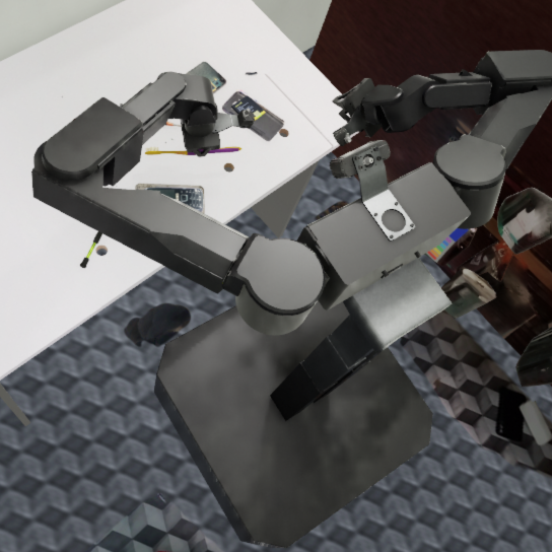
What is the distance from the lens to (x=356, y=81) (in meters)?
2.080

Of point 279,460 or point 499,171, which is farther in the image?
point 279,460

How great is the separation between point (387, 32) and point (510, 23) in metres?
0.402

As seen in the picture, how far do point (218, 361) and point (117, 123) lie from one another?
90.1 cm

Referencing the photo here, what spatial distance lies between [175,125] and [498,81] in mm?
670

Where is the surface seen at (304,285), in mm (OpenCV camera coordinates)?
(42, 14, 968)

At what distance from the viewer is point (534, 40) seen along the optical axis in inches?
60.32

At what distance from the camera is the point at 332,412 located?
180.8 centimetres

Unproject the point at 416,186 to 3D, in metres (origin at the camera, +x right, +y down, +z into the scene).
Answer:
(0.227, -0.145, 1.072)

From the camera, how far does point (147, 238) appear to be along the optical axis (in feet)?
3.219

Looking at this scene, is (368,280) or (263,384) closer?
(368,280)

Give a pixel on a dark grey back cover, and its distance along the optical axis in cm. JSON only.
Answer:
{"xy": [272, 125], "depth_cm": 150.0}

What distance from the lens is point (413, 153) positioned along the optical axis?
2.070 meters

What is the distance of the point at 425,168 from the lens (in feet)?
3.571

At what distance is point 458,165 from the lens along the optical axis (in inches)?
43.86

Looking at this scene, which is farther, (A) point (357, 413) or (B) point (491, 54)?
(A) point (357, 413)

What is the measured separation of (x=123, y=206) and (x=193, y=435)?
895 millimetres

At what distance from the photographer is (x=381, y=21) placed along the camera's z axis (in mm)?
1857
